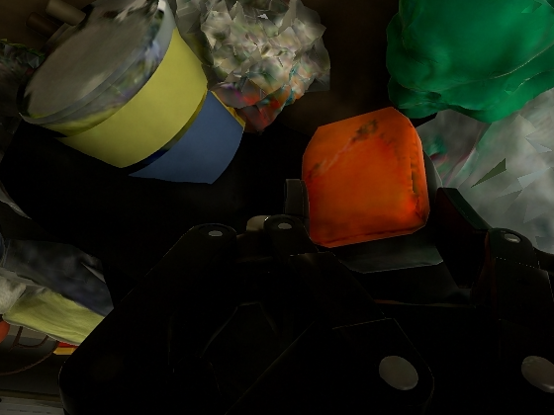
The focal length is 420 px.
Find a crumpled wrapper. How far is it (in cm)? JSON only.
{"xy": [241, 58], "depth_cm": 16.4}
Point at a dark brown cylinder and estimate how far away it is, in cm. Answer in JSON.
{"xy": [47, 30], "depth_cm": 18.8}
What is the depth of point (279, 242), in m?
0.110
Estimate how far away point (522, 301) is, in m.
0.087
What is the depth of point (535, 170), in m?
0.178
